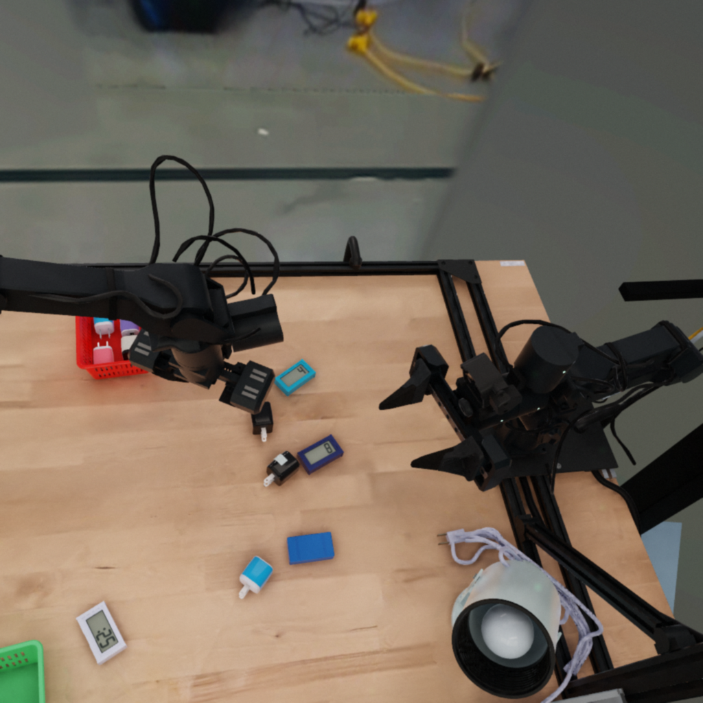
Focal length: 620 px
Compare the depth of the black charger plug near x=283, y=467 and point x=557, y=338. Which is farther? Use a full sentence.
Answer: Ranking the black charger plug near x=283, y=467 and point x=557, y=338 by depth, the farther comes out as the black charger plug near x=283, y=467.
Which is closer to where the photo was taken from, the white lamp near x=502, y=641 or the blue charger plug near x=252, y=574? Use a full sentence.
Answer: In the comparison between the white lamp near x=502, y=641 and the blue charger plug near x=252, y=574, the closer to the camera is the white lamp.
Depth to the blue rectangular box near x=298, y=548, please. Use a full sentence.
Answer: Measured from the camera, the blue rectangular box near x=298, y=548 is 83.0 cm away.
